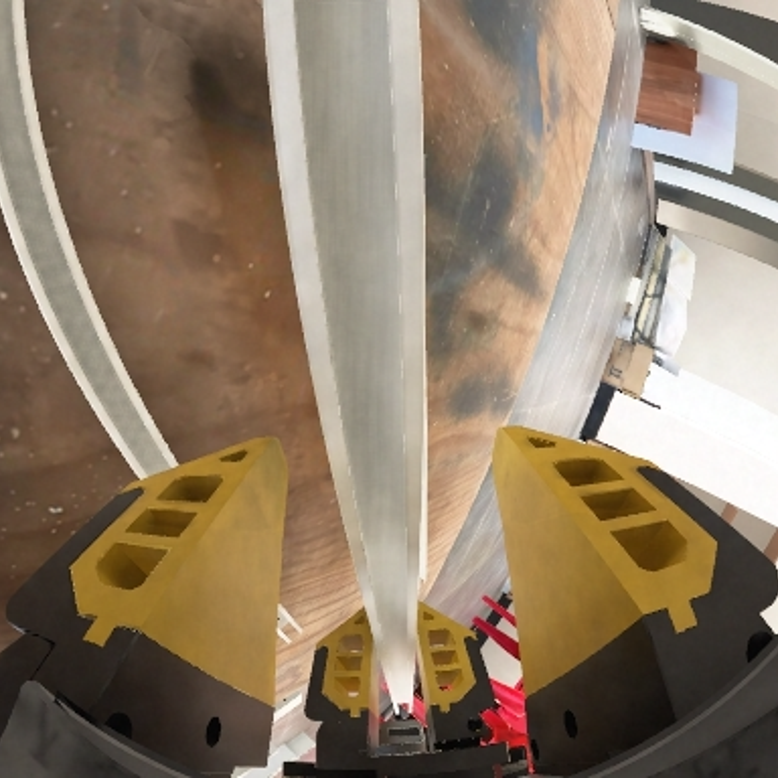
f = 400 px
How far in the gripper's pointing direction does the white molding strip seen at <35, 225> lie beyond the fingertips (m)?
About 0.036 m
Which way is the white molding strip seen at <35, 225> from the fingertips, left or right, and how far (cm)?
Left: 11.4 cm
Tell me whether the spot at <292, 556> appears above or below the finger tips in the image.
Below
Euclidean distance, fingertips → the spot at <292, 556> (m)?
About 0.273 m
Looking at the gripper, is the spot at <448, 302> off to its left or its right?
Right
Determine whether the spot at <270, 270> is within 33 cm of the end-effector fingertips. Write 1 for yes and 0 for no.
1
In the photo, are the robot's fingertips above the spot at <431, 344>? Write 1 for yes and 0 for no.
0
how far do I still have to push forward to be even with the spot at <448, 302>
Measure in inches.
About 10.4 in
